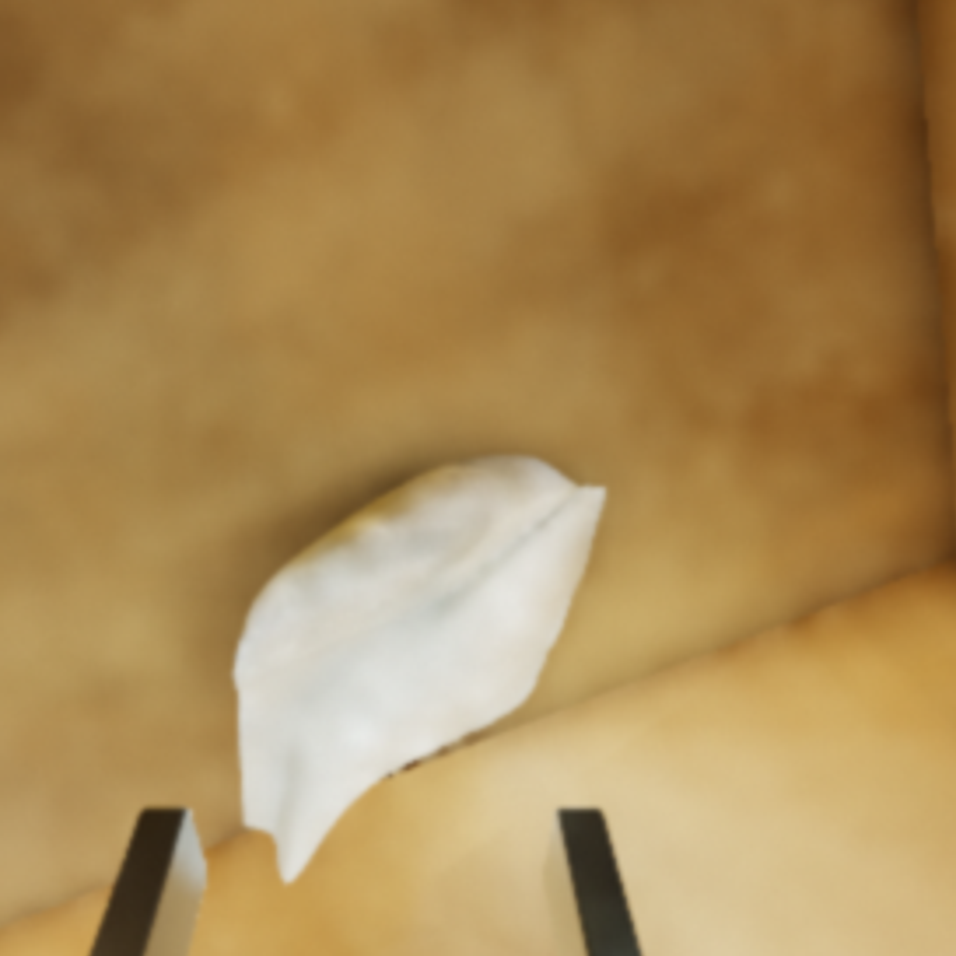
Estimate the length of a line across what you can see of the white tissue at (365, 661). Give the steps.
True size ~ 8.6 cm
Opposite edges: (241, 757), (595, 487)
Apparent size = sqrt((595 - 241)**2 + (757 - 487)**2) = 445 px
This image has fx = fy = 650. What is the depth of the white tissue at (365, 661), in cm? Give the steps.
Depth = focal length * true size / apparent size = 650 * 8.6 / 445 = 12.6 cm
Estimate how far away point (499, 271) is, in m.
0.109
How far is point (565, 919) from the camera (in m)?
0.096
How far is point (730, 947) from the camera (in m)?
0.119
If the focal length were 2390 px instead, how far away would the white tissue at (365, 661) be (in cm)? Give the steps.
Depth = focal length * true size / apparent size = 2390 * 8.6 / 445 = 46.2 cm
